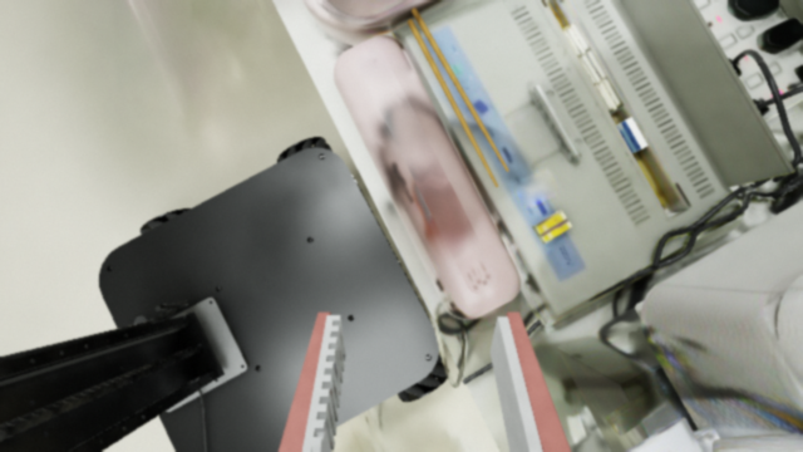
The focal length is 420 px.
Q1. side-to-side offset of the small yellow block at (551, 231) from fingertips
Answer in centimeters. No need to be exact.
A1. right: 16 cm

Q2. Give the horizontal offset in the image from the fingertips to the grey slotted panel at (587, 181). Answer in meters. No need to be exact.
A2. right: 0.20 m

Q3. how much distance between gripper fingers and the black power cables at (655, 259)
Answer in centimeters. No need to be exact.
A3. approx. 41 cm

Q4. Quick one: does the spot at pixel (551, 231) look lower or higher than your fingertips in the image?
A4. higher

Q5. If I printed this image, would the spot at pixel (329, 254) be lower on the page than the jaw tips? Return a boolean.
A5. false

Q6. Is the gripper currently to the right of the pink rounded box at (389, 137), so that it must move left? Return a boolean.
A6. true

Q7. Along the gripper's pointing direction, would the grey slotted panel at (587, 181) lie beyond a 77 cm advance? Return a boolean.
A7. false

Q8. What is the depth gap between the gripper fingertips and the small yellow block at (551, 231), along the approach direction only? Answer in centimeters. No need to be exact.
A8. approx. 27 cm

